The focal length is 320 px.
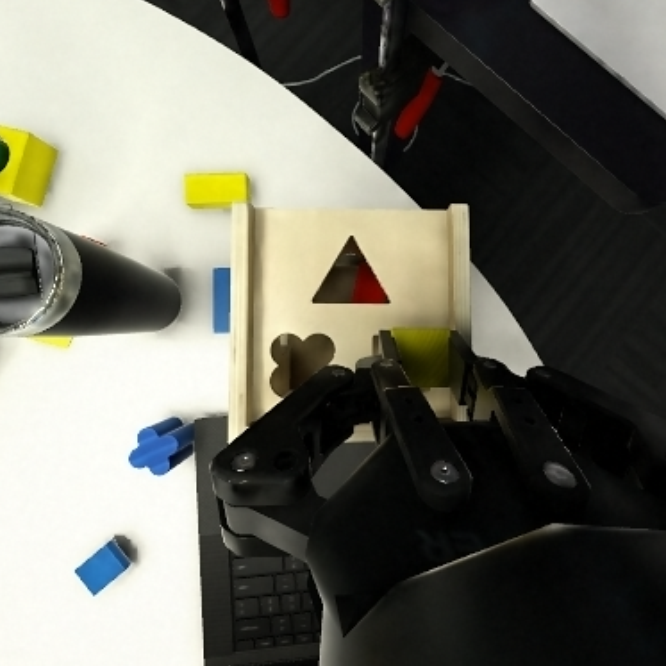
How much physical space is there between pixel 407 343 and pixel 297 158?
0.271m

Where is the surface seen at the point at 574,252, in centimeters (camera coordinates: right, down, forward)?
(81.5, -27.2, 97.2)

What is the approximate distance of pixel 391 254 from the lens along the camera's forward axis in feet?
0.639

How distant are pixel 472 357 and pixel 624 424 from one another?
0.054 m

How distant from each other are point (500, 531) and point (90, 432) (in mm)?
389

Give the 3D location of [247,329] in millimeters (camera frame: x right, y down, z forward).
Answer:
(-45, -3, 188)

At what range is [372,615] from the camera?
0.045 m

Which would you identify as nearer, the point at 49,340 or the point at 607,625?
the point at 607,625

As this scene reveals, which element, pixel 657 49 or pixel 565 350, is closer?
pixel 657 49

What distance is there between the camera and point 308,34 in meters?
1.049

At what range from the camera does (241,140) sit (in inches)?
13.33

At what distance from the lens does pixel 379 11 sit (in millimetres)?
347

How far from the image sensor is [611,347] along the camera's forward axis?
95.8 cm

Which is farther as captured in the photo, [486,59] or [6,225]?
[6,225]

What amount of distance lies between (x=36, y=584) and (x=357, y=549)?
440 millimetres

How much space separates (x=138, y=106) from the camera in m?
0.347

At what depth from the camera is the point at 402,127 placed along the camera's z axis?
1.016 ft

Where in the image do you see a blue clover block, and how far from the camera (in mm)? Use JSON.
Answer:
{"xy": [159, 452], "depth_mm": 295}

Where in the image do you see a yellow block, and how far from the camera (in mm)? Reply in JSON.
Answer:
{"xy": [20, 183], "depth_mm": 326}

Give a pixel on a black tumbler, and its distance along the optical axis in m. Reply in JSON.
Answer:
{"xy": [127, 284], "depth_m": 0.249}
